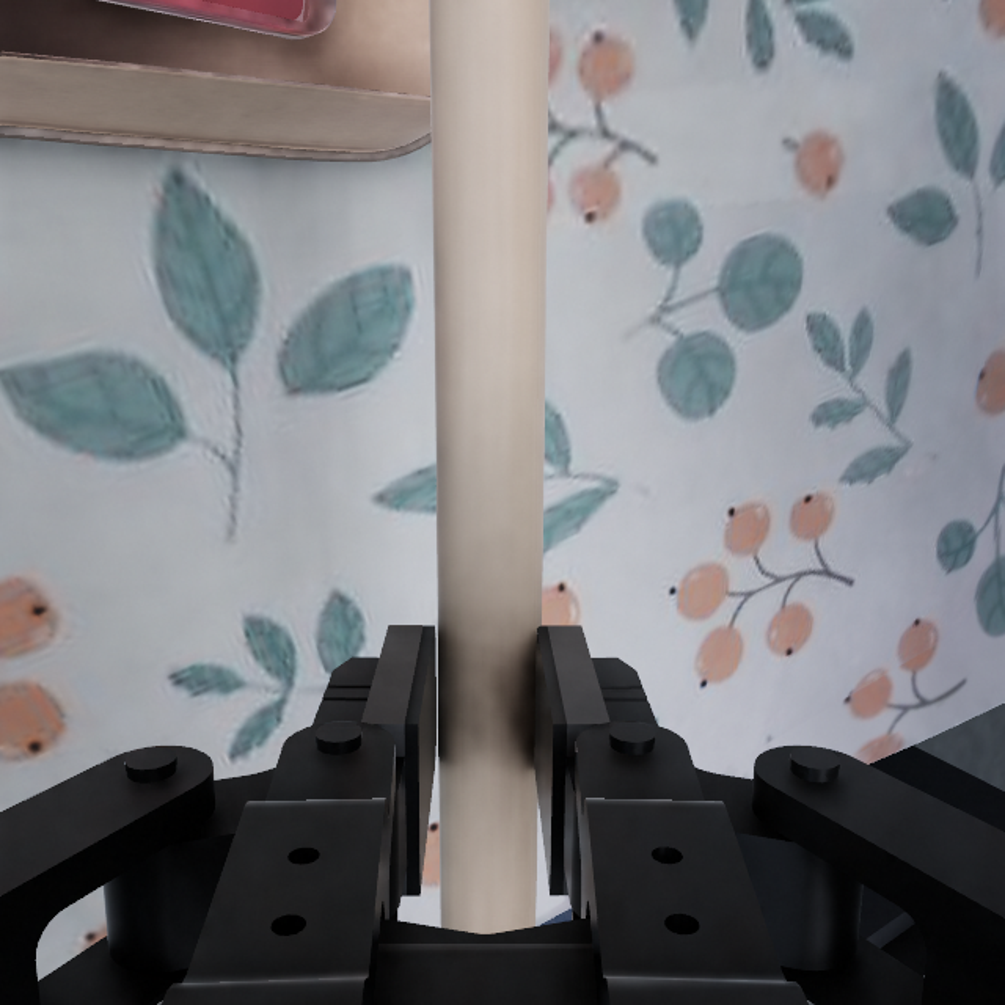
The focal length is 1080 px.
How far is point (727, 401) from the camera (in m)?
0.369
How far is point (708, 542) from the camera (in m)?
0.378
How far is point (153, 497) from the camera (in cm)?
28.7
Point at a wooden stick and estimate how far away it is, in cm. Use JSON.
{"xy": [489, 182], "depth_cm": 13.7}
